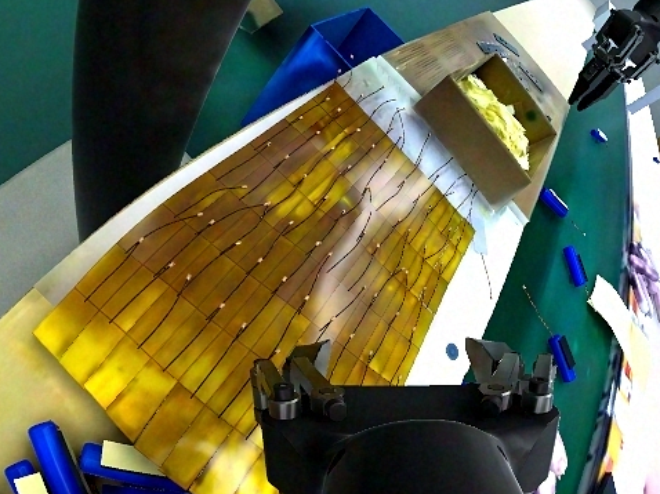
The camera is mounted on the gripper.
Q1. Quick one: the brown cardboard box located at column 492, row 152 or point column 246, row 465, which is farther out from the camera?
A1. The brown cardboard box located at column 492, row 152 lies farther out.

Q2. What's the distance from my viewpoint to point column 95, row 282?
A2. Roughly 24.6cm from the viewpoint.

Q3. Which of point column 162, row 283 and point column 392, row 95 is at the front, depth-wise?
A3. point column 162, row 283

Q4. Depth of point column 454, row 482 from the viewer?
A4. Around 6.3cm.

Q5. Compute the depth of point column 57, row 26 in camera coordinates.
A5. I'd estimate 109.3cm.

